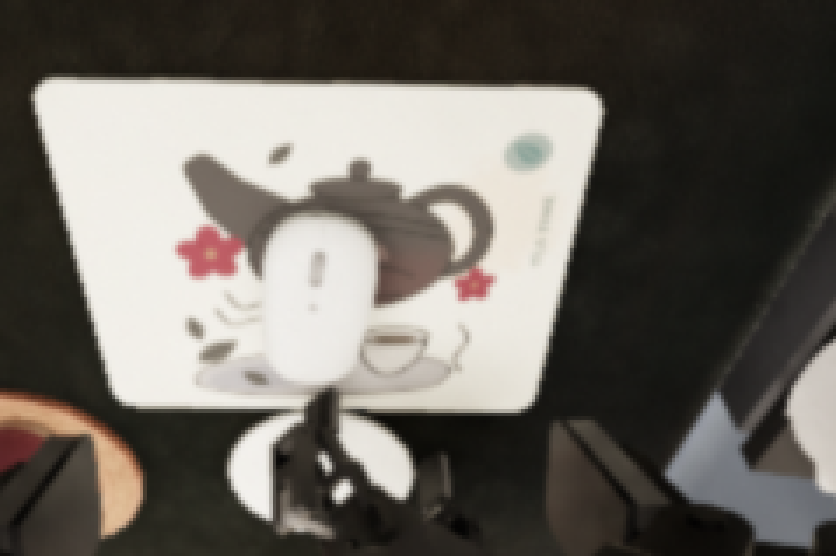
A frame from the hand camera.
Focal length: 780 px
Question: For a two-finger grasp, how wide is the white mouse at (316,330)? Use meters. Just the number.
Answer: 0.057

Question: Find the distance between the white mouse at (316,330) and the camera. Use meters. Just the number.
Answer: 0.409

